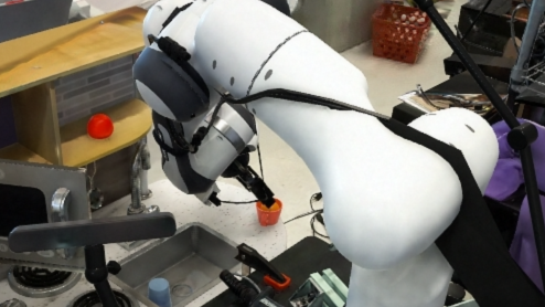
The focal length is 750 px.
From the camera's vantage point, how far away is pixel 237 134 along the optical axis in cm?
128.7

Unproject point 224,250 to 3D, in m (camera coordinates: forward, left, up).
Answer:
(1.557, 0.100, -0.201)

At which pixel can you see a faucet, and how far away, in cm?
(135, 182), 147.6 cm

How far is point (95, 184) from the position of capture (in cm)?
159.7

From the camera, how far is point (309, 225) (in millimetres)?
2590

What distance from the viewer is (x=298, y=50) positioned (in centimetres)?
78.1

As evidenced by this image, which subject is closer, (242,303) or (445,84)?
(242,303)

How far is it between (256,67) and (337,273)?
57.3 centimetres

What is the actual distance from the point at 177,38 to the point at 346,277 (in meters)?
0.553

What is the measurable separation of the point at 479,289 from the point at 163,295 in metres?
0.779

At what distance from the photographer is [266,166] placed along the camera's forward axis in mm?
2921

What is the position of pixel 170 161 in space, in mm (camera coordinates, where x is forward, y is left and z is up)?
(1239, 167, -14)

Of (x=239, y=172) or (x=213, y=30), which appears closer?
(x=213, y=30)

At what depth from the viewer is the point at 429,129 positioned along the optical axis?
76.2cm

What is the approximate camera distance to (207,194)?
4.562ft

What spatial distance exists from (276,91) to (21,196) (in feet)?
1.506

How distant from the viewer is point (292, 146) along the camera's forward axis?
79.4 cm

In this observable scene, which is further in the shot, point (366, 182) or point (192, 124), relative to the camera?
point (192, 124)
